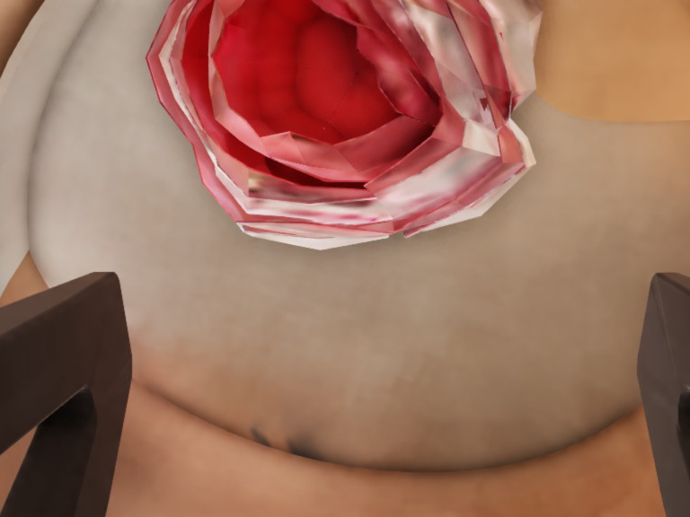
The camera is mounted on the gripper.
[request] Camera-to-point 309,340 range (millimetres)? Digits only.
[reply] 183
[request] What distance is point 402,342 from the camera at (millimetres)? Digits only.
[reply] 181
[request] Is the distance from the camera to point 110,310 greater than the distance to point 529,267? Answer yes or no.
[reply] No
